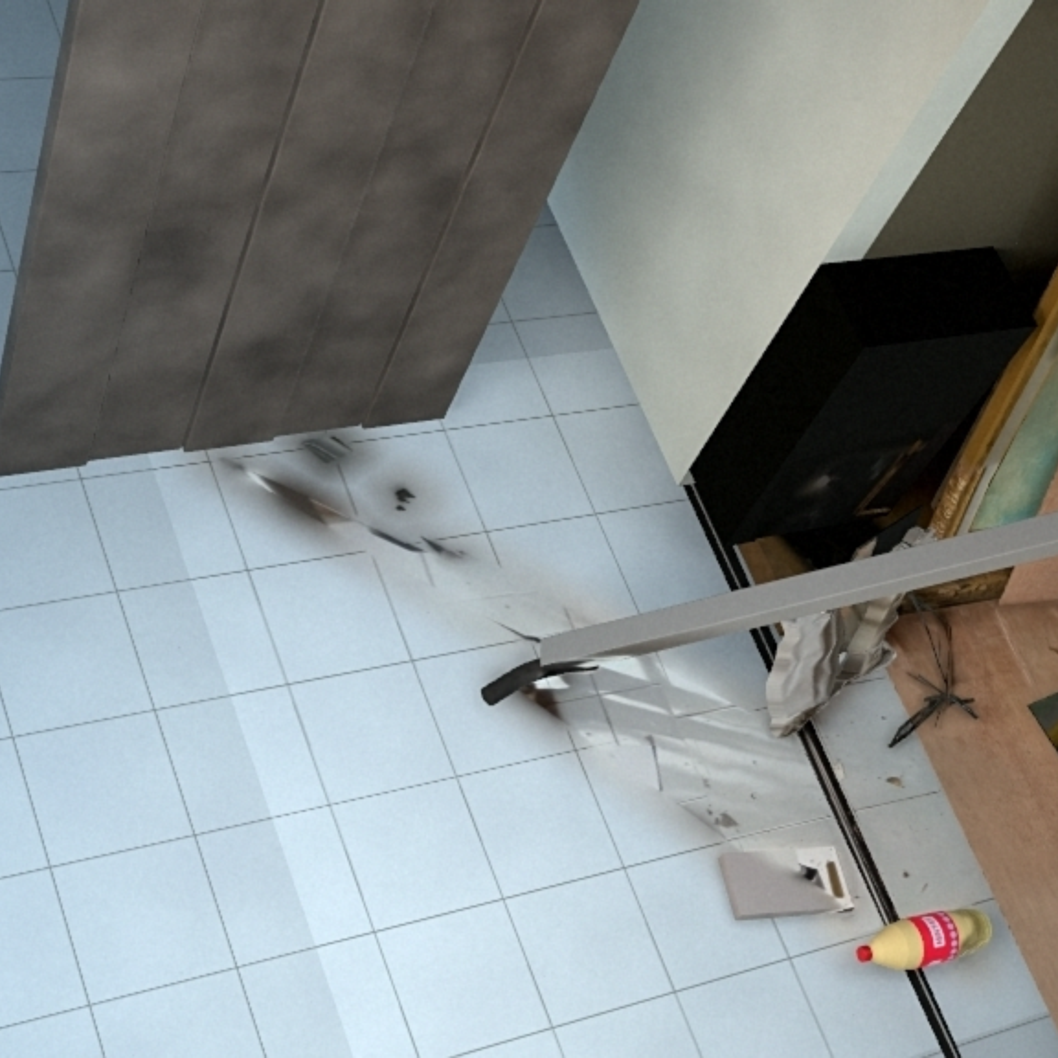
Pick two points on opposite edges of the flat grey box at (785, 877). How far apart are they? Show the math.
Physical size ~ 14.4 cm
Edge pixels: (783, 848), (788, 916)
Size in pixels = sqrt((788 - 783)**2 + (916 - 848)**2) = 68 px
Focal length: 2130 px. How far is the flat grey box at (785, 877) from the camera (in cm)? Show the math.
Distance from the camera = focal length * physical size / size in pixels = 2130 * 14.4 / 68 = 451.1 cm
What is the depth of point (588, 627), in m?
4.408
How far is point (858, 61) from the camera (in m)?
4.047
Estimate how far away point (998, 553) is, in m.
4.100
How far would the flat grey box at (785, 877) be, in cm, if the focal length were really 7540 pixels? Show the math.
Distance from the camera = focal length * physical size / size in pixels = 7540 * 14.4 / 68 = 1596.7 cm
